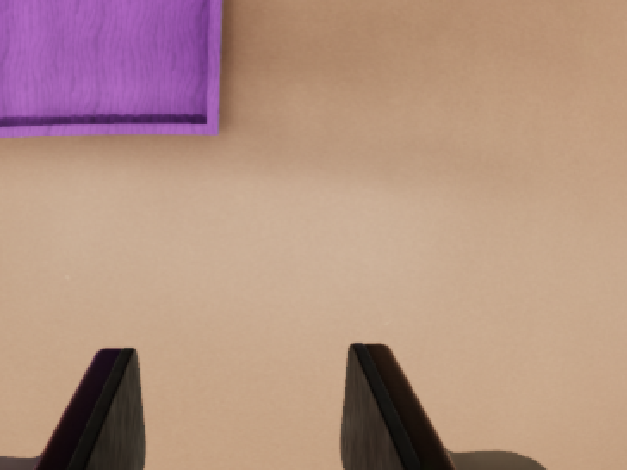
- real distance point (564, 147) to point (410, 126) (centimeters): 15
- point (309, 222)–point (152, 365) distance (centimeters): 18
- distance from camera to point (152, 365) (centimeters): 46
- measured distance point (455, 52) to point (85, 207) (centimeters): 33
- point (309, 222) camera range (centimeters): 45
